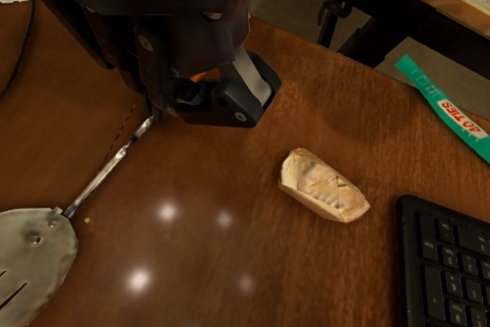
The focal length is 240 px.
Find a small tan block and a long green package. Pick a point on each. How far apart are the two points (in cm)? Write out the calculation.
Small tan block: at (337, 193), depth ≈ 18.0 cm
Long green package: at (449, 117), depth ≈ 27.2 cm
Gap across the image ≈ 17.4 cm
Depth gap = 27.2 - 18.0 = 9.2 cm
Straight-line distance = √(gap across the image² + depth gap²) = √(17.4² + 9.2²) = 19.7 cm
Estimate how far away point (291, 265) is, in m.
0.182
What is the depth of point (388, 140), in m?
0.246
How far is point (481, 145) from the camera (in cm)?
26.5
